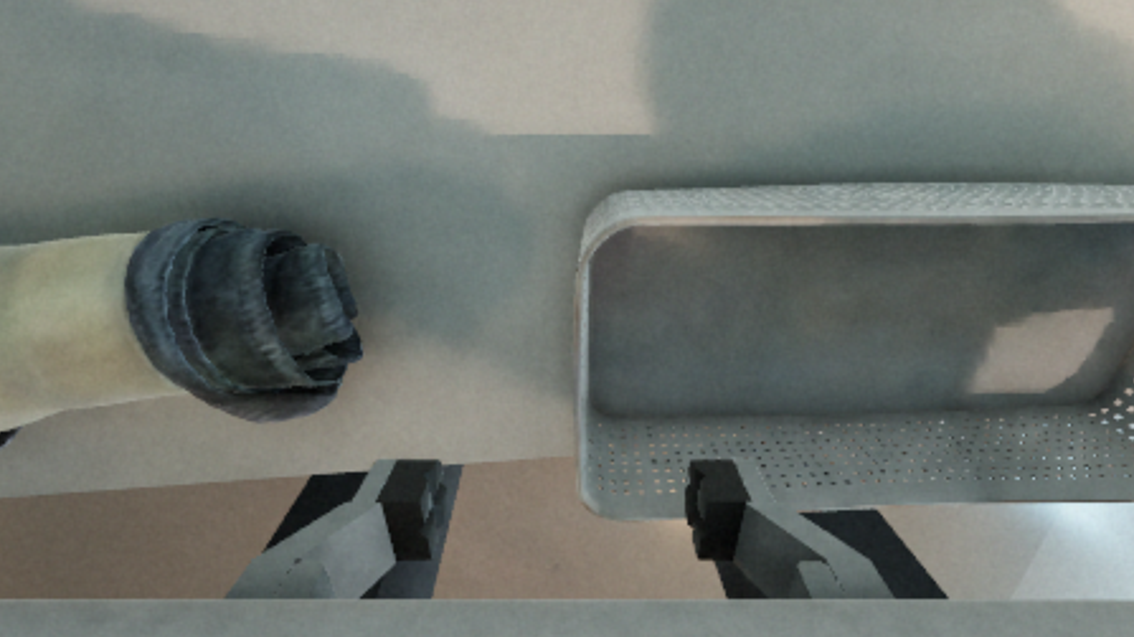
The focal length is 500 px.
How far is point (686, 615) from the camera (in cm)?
7.2
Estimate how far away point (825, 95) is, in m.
0.16
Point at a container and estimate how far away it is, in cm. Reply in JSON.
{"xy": [823, 328], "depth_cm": 19.8}
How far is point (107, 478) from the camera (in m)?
0.22
